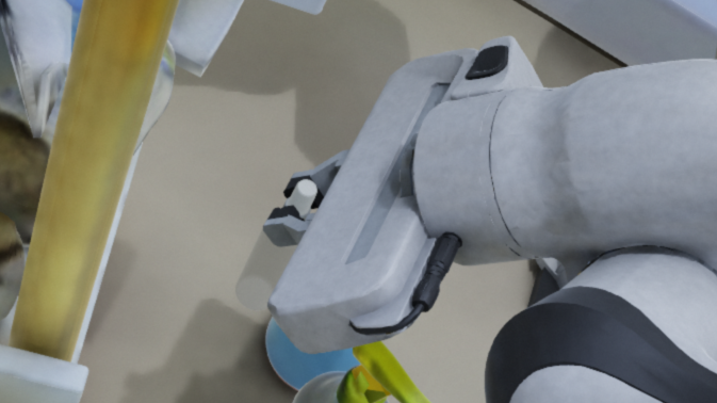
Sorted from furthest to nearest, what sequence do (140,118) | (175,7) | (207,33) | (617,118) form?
(207,33) → (617,118) → (140,118) → (175,7)

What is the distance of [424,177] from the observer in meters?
0.67

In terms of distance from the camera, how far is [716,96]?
0.59 m

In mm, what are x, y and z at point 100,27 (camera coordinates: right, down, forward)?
(-75, -51, 398)

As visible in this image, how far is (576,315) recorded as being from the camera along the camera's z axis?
57.1 centimetres

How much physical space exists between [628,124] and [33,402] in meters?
0.28

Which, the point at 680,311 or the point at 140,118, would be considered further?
the point at 680,311

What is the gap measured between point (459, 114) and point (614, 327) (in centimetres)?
16.0

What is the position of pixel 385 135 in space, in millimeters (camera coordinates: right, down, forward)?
(15, -37, 752)

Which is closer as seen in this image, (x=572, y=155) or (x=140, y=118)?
(x=140, y=118)

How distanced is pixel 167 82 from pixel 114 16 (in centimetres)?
27.8

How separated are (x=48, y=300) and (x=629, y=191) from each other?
26.2cm

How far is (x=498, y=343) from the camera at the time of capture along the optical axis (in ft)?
1.97

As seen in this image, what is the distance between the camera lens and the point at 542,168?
2.091 ft

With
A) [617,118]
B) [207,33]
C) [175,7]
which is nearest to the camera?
[175,7]

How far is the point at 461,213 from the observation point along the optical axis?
665 mm

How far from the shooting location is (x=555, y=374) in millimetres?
565

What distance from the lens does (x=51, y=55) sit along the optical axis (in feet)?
2.06

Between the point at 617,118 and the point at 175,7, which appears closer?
the point at 175,7

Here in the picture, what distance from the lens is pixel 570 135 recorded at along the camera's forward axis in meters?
0.62

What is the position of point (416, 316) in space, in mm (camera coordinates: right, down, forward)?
(28, 55, 647)

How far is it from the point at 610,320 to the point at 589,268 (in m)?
0.08

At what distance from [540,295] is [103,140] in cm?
77.0
